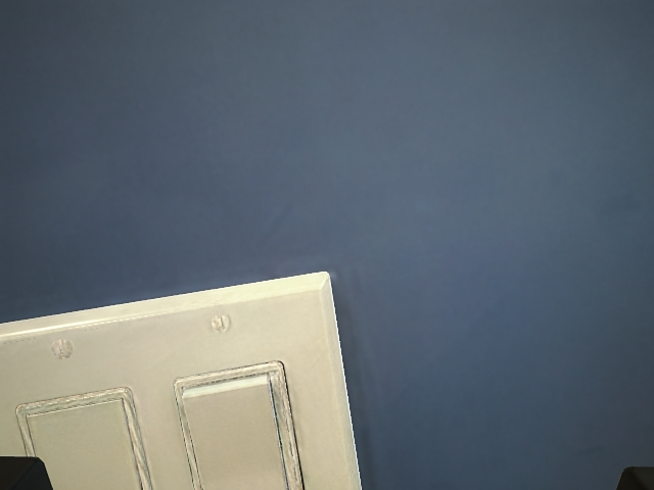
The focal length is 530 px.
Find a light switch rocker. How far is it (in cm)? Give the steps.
Pixel: (224, 415)
Edge pixels: (193, 446), (277, 431)
Span in pixels = √((277 − 193)² + (446 − 431)²) = 85 px
True span ≈ 2.6 cm
Distance = focal length × true span / span in pixels = 530 × 2.6 / 85 = 16.2 cm
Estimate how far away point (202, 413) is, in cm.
15.8
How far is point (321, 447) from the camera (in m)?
0.168
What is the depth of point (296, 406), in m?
0.165
